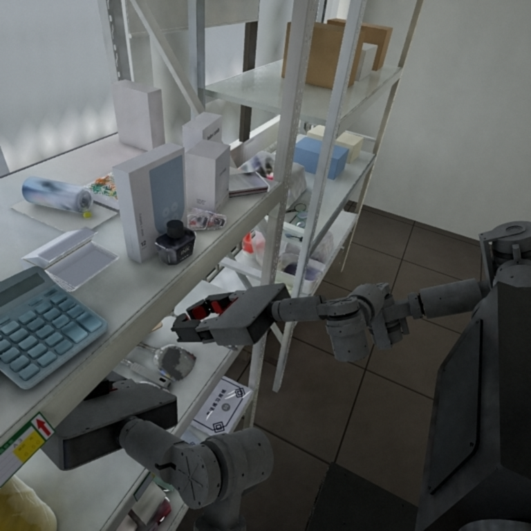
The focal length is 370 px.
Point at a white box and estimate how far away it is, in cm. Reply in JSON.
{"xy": [159, 180], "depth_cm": 56.4}
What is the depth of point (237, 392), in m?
1.422
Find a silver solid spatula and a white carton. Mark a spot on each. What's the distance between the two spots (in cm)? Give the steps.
Silver solid spatula: pixel (174, 358), depth ≈ 94.4 cm
White carton: pixel (137, 131), depth ≈ 91.5 cm
Difference in the image plane ≈ 57.6 cm
Depth difference = 94.4 - 91.5 = 2.9 cm
Straight-line distance = √(difference in the image plane² + depth difference²) = √(57.6² + 2.9²) = 57.7 cm
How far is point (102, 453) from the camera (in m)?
0.503
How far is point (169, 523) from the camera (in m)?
1.087
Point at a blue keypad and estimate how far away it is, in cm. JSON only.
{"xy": [43, 319], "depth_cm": 47.2}
